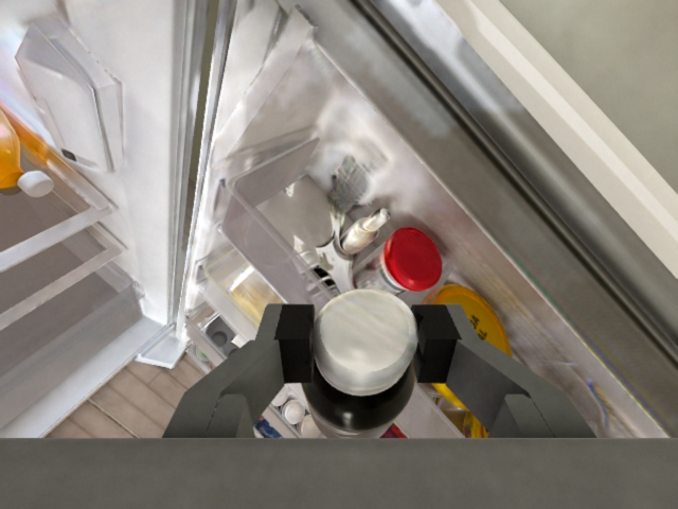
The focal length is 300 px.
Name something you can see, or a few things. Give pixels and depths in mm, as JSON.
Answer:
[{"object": "small white bottle", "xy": [357, 231], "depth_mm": 277}]

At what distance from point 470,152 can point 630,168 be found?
0.11 meters

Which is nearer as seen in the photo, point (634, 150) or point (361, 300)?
point (361, 300)

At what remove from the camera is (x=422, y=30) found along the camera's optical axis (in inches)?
5.46

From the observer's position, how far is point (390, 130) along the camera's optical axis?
0.24m

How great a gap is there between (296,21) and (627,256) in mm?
195

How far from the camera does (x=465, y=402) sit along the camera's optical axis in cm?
8.3

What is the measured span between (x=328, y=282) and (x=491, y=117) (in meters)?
0.16

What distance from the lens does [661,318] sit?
14.8 cm

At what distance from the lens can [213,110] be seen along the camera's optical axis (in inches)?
9.78

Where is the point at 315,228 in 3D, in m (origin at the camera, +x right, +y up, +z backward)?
(-0.023, 0.025, -0.299)

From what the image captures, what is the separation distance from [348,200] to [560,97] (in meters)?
0.19

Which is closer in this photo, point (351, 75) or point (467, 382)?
point (467, 382)

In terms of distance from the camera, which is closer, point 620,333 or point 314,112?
point 620,333

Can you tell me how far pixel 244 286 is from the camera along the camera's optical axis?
0.38 m

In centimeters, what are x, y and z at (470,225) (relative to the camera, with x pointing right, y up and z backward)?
(10.7, 2.4, -24.8)

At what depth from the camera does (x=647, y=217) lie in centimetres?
15.2

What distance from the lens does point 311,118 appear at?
9.26 inches
